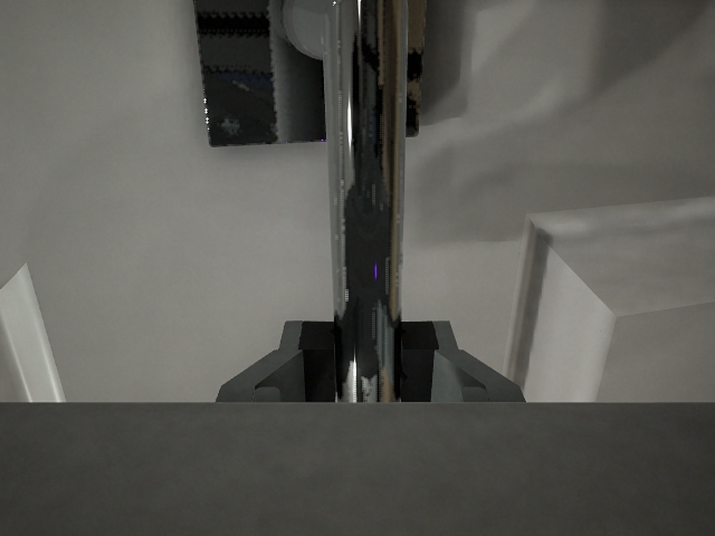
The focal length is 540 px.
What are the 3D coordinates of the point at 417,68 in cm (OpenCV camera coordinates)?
(1.8, -6.0, 16.4)

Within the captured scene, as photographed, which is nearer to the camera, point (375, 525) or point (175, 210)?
point (375, 525)

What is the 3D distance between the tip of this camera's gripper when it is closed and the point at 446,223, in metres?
0.063

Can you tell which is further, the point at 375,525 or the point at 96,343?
the point at 96,343

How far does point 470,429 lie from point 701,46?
18.3 cm

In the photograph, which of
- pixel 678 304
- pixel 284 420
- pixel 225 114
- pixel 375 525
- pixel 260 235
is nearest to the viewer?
pixel 375 525

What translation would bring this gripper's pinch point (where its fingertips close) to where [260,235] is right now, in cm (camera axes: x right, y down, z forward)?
(-3.6, -3.2, 2.3)

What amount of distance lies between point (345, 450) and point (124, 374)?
0.126m

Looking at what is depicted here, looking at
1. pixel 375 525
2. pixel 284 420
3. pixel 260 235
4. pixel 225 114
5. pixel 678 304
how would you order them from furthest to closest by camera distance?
pixel 678 304, pixel 260 235, pixel 225 114, pixel 284 420, pixel 375 525

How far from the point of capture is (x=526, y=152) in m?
0.199

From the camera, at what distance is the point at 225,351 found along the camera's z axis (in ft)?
0.656

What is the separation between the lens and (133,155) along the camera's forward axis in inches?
6.42

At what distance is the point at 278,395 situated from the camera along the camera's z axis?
12.2 cm

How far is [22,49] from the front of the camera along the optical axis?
14.4cm

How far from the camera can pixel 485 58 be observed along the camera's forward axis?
7.08 inches

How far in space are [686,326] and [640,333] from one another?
27 millimetres

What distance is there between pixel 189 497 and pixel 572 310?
0.667ft

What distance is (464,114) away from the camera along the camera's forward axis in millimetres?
186

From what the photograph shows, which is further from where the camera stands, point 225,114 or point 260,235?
point 260,235

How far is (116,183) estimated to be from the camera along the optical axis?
0.165 m

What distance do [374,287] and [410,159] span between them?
0.074 m

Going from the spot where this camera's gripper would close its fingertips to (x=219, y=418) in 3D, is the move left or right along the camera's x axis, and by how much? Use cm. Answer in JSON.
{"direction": "left", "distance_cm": 2.9}

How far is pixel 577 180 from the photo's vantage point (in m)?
0.210

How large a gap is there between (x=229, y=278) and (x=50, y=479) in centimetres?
10.3

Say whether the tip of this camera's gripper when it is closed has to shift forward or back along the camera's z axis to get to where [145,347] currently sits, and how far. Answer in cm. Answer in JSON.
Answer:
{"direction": "forward", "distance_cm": 2.9}

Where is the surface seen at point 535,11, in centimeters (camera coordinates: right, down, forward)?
(5.8, -8.4, 17.8)

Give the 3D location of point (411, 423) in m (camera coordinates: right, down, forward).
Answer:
(0.010, 0.029, 0.102)
